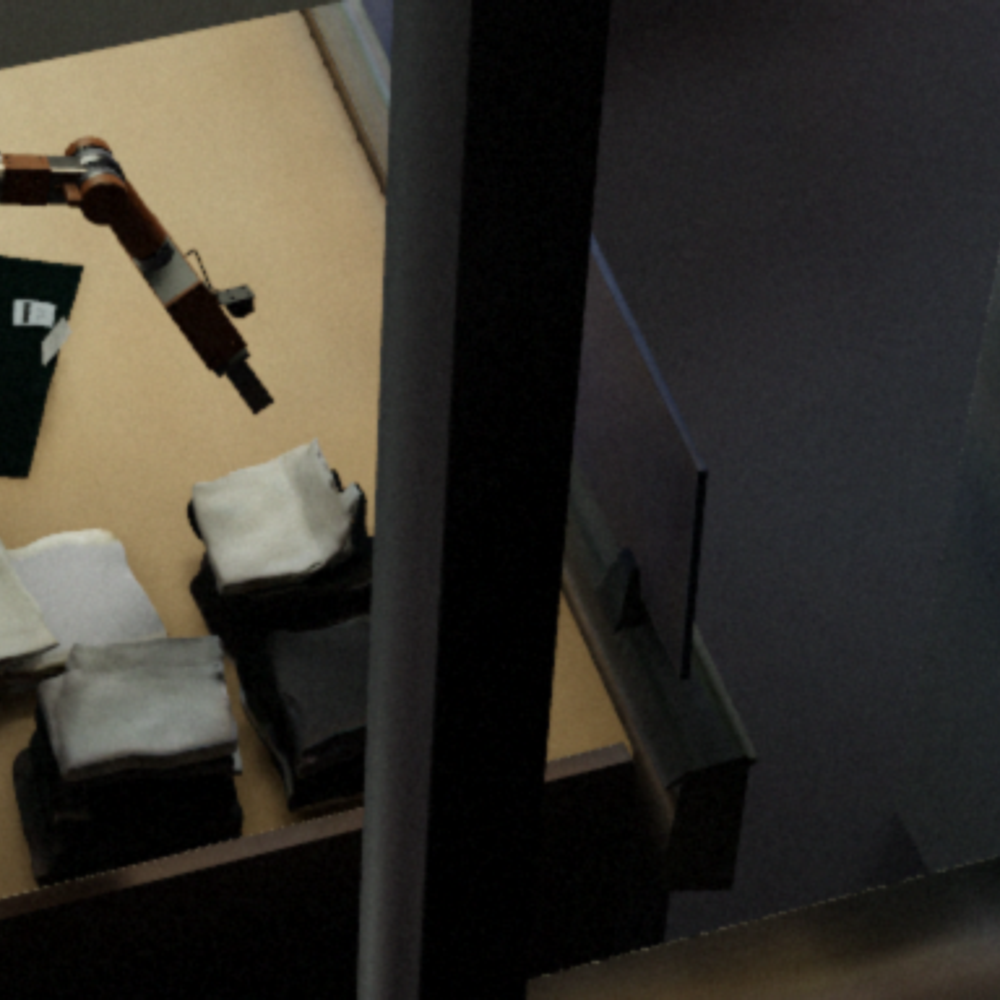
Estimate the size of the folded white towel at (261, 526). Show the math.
Real span ≈ 16.0 cm
Edge pixels: (205, 548), (359, 490)
Apparent span = sqrt((359 - 205)^2 + (548 - 490)^2) = 165 px
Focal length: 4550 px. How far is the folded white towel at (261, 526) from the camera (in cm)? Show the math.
Distance = focal length * real span / apparent span = 4550 * 16.0 / 165 = 441.2 cm
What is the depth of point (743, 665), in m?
5.439
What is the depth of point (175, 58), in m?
4.999
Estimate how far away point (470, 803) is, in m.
3.257
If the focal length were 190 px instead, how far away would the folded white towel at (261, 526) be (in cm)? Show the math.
Distance = focal length * real span / apparent span = 190 * 16.0 / 165 = 18.4 cm
